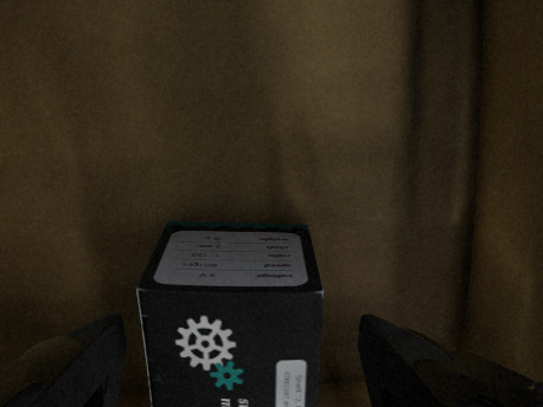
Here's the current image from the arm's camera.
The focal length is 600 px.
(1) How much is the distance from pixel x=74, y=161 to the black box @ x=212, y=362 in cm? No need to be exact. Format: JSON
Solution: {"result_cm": 9}
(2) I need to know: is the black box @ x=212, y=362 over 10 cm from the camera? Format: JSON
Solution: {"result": true}
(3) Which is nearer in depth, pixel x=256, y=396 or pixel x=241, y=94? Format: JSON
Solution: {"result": "pixel x=256, y=396"}
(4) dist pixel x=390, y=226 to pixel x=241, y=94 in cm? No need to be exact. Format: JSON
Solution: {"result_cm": 7}
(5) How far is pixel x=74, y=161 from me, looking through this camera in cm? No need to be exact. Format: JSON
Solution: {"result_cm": 19}
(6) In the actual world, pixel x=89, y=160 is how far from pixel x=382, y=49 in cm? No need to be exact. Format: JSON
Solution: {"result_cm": 10}
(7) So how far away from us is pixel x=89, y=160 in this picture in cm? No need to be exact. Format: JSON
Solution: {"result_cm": 19}
